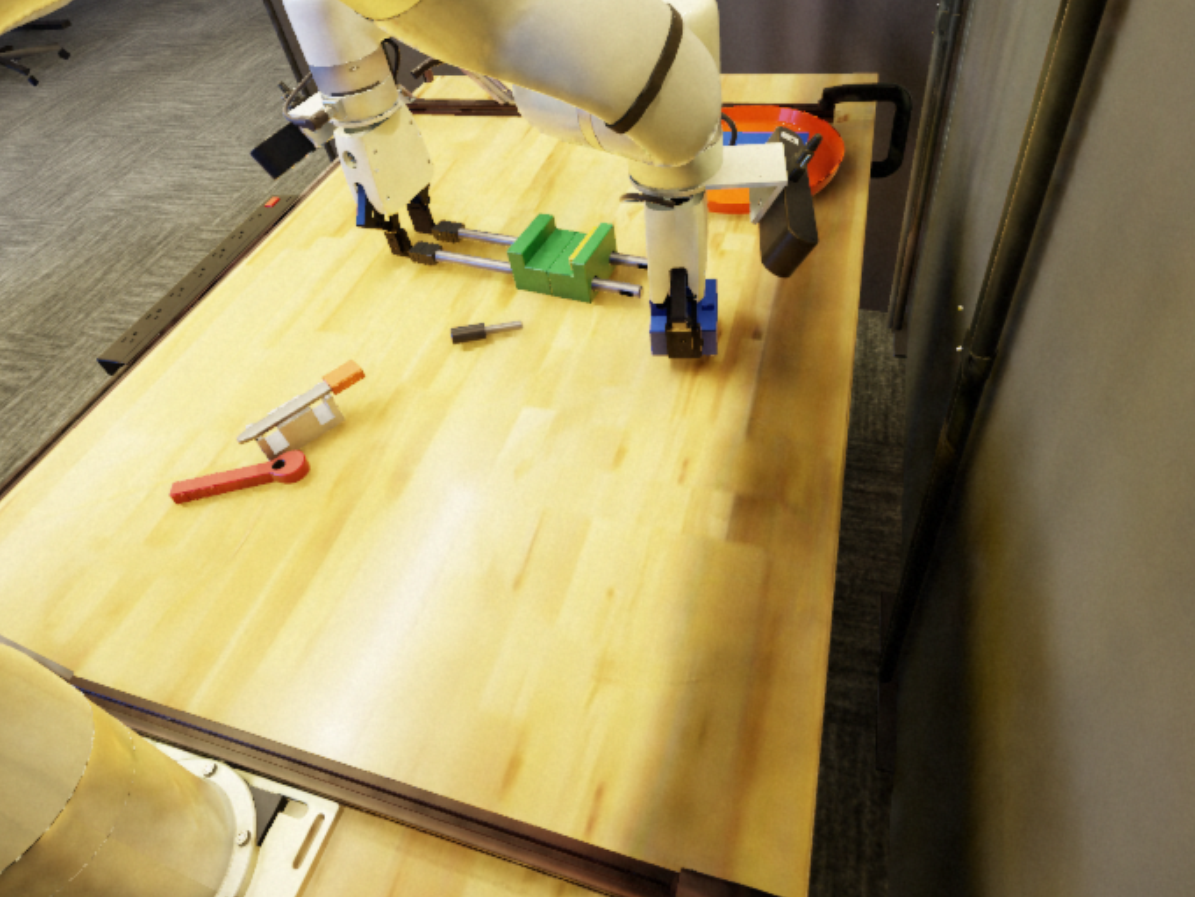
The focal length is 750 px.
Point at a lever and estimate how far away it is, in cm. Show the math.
Position in the image: (297, 462)
Endpoints: (172, 499), (308, 462)
Size in the image = √((308 - 172)² + (499 - 462)²) = 141 px
True size ≈ 12.5 cm
Distance = focal length · true size / size in the image = 750 · 12.5 / 141 = 66.5 cm
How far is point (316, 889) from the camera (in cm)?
45.0
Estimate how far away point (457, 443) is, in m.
0.696
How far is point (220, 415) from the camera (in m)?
0.766
